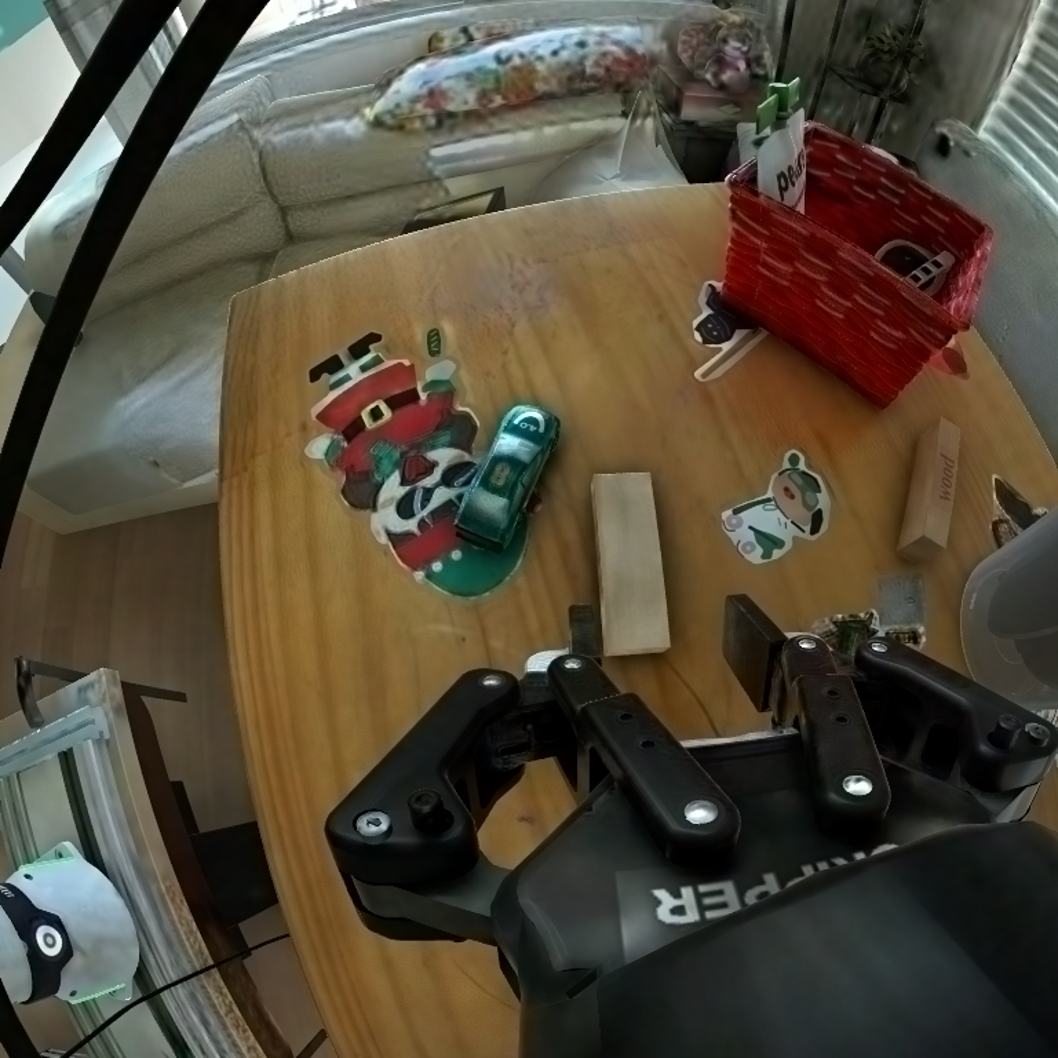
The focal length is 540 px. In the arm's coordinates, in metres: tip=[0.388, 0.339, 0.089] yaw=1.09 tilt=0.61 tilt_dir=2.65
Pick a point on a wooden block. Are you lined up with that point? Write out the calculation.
Wooden block: at (620, 500)
Spot straight below the gripper: (640, 643)
Offset right in the image ≈ -0.003 m
Offset up in the image ≈ 0.060 m
Image right, in the arm's axes = (cos(yaw), sin(yaw)) = (cos(1.09), sin(1.09)) = (0.462, 0.887)
Image up, in the arm's axes = (-sin(yaw), cos(yaw)) = (-0.887, 0.462)
Move = offset right * image right + offset up * image up = -0.003 * (0.462, 0.887) + 0.060 * (-0.887, 0.462) = (-0.055, 0.025) m
Target = tip + move = (0.388, 0.339) + (-0.055, 0.025) = (0.333, 0.364) m
Length of the move = sqrt((-0.055)^2 + 0.025^2) = 0.060 m
Lined up (within 0.02 m)? 0.060 >= 0.02, so no
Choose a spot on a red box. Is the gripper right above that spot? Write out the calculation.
Red box: at (828, 303)
Spot straight below the gripper: (640, 643)
Offset right in the image ≈ 0.112 m
Offset up in the image ≈ 0.153 m
Image right, in the arm's axes = (cos(yaw), sin(yaw)) = (cos(1.09), sin(1.09)) = (0.462, 0.887)
Image up, in the arm's axes = (-sin(yaw), cos(yaw)) = (-0.887, 0.462)
Move = offset right * image right + offset up * image up = 0.112 * (0.462, 0.887) + 0.153 * (-0.887, 0.462) = (-0.084, 0.170) m
Target = tip + move = (0.388, 0.339) + (-0.084, 0.170) = (0.304, 0.509) m
Length of the move = sqrt((-0.084)^2 + 0.170^2) = 0.190 m
Lined up (within 0.02 m)? 0.190 >= 0.02, so no
